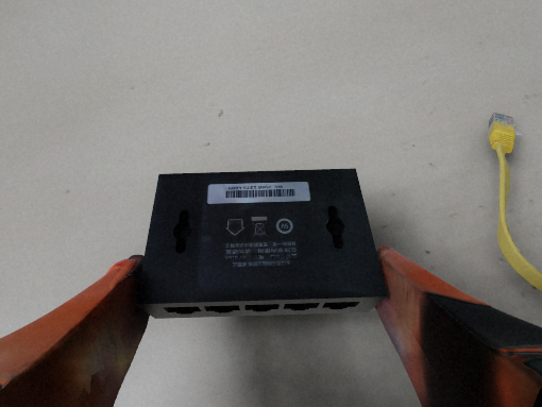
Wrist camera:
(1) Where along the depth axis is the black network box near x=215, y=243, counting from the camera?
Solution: 11.5 centimeters
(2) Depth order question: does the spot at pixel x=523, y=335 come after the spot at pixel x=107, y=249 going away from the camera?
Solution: no
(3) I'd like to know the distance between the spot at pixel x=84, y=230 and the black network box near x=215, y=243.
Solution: 11.5 centimeters
